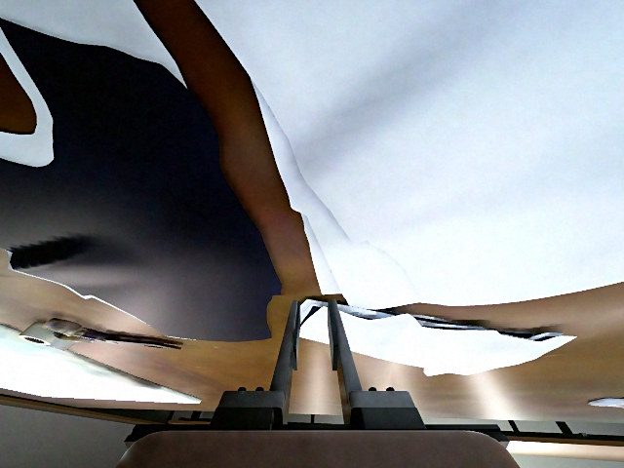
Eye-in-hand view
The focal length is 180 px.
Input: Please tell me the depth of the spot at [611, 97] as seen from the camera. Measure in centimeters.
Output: I'd say 11.2 centimeters.
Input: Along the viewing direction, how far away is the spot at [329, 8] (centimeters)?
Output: It's roughly 9.6 centimeters from the lens.
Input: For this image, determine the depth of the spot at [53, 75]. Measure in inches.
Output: Its depth is about 5.1 inches.
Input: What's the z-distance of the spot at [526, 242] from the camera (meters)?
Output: The depth is 0.185 meters.
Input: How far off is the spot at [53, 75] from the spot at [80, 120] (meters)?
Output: The distance is about 0.027 meters.
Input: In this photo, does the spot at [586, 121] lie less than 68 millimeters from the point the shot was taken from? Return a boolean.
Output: false
